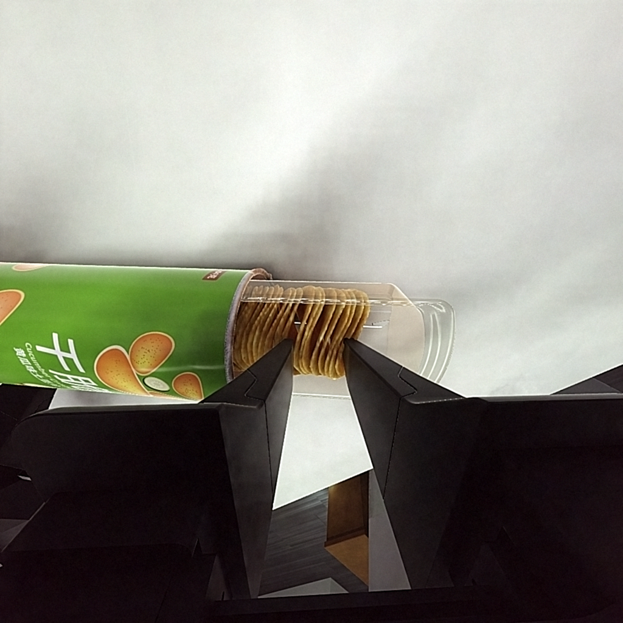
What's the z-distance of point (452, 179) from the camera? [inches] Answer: Along the camera's viewing axis, point (452, 179) is 4.7 inches out.
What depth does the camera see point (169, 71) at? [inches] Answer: From the look of it, point (169, 71) is 4.5 inches from the camera.
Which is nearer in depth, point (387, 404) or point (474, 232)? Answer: Looking at point (387, 404) and point (474, 232), the camera sits closer to point (387, 404).
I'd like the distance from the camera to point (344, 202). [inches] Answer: The range from the camera to point (344, 202) is 5.0 inches.
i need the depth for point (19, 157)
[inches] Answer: The camera's distance to point (19, 157) comes out to 5.4 inches.
